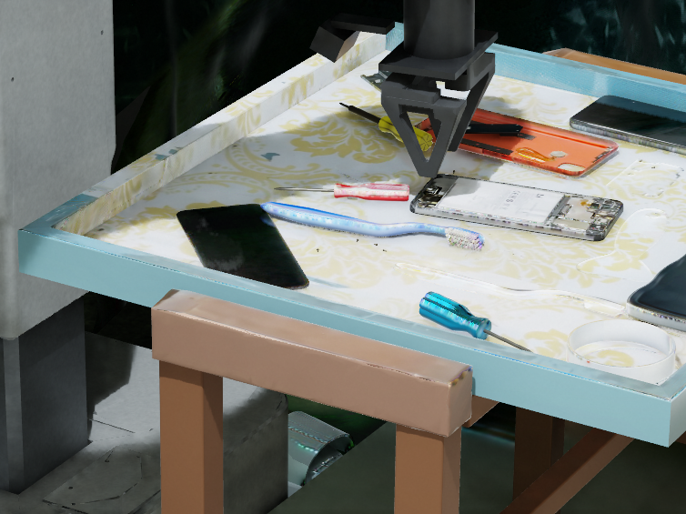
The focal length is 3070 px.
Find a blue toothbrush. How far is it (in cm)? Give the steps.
Position in the image: (326, 221)
Opposite edges: (265, 211), (483, 241)
Size in pixels = sqrt((483 - 265)**2 + (241 - 211)**2) = 220 px
True size ~ 18.3 cm
Depth = focal length * true size / size in pixels = 3070 * 18.3 / 220 = 255.4 cm
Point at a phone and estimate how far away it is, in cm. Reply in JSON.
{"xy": [517, 203], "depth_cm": 251.5}
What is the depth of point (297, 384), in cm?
226.8
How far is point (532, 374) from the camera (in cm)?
222.0
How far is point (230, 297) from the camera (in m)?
2.33
